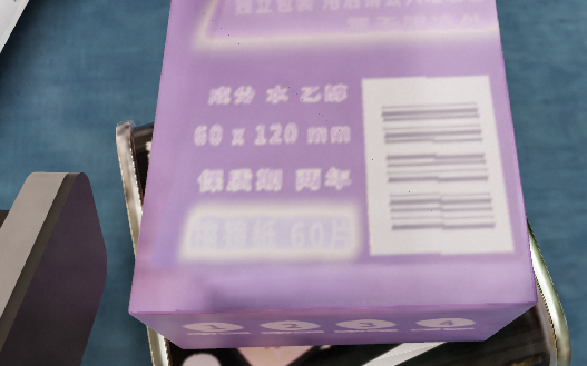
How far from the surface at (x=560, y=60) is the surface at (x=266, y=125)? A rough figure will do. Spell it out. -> Six inches
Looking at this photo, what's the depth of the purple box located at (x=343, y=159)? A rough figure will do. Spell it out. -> Five inches
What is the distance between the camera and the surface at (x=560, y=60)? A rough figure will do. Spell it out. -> Ten inches
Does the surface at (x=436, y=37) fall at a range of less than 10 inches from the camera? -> Yes
